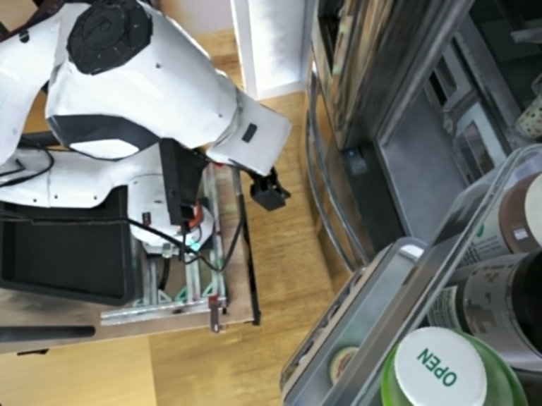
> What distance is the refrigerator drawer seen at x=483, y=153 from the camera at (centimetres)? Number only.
91.2
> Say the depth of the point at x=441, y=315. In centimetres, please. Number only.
25.0
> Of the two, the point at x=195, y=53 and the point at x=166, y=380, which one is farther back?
point at x=166, y=380
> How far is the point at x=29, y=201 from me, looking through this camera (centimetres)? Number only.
66.0
